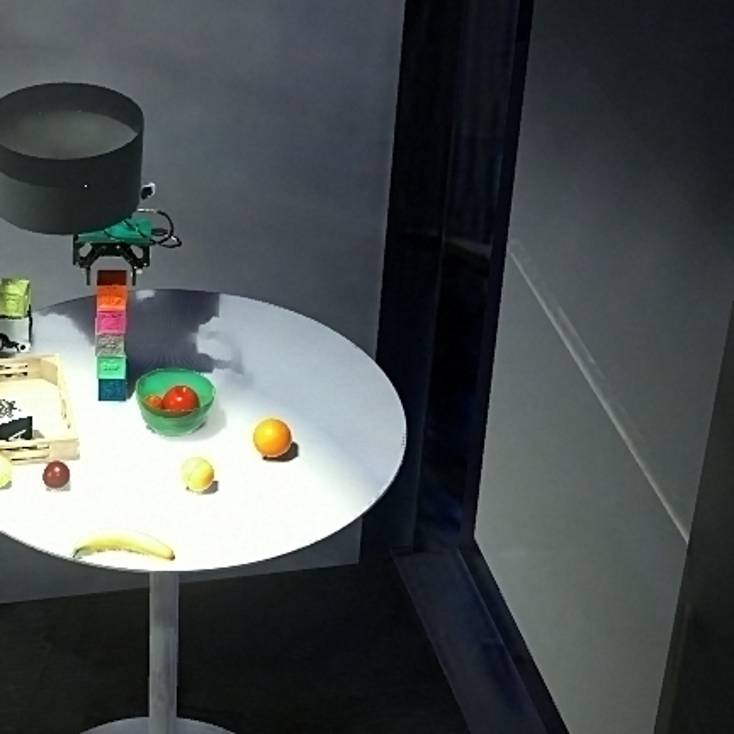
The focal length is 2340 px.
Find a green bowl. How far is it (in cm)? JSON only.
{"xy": [184, 378], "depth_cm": 451.8}
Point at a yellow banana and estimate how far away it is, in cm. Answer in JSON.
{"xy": [148, 546], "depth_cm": 415.4}
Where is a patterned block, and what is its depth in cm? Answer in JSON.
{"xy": [19, 340], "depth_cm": 468.3}
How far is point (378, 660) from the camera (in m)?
5.52
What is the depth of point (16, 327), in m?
4.67
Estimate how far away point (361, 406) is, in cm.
454.0
